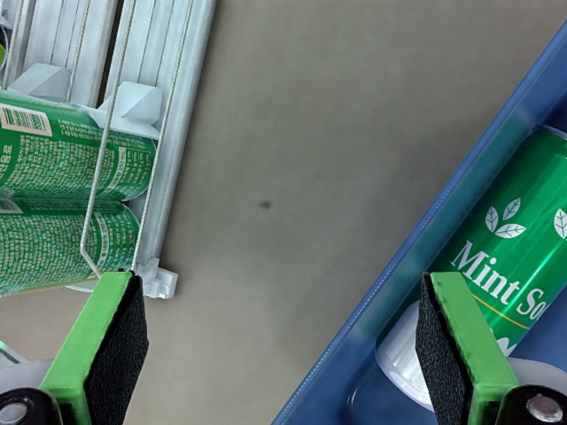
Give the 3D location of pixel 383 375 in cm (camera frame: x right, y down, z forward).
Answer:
(5.6, 9.2, 31.0)

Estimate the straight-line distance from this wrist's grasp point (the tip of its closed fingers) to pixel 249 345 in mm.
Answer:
223

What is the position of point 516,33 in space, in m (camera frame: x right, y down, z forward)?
(0.122, -0.094, 0.289)

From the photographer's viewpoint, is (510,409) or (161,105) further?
(161,105)

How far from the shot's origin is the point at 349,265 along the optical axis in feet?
1.06

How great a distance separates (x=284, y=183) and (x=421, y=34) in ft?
0.38

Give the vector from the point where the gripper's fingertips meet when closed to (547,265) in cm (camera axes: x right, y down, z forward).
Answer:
(11.1, 0.2, 9.9)

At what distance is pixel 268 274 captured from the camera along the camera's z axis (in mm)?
341

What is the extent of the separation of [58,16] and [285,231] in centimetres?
22.5

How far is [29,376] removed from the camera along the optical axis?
9.8 cm

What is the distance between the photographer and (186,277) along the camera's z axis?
36.3 centimetres

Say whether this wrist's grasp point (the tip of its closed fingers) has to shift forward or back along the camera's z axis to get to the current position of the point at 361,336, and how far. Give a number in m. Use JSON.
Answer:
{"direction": "forward", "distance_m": 0.118}

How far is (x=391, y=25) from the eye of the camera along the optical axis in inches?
12.34

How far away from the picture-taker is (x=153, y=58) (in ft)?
1.18

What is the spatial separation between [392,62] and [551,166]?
117mm

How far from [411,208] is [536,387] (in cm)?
22.7

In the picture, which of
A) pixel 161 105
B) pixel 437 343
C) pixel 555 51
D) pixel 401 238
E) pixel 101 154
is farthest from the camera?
pixel 161 105

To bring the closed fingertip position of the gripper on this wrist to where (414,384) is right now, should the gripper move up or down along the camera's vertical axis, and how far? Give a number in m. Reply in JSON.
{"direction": "down", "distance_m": 0.058}

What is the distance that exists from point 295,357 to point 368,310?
12.4cm

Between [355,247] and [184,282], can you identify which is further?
[184,282]

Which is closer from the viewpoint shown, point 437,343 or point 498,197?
point 437,343

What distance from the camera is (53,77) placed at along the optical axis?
374 mm

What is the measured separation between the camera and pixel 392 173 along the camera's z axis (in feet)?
1.03

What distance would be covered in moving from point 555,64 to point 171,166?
0.23 meters

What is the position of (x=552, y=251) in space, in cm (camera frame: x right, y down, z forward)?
(11.2, 1.6, 23.1)

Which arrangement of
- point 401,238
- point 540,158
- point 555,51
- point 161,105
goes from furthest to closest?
point 161,105 > point 401,238 > point 540,158 > point 555,51

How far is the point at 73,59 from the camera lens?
385mm
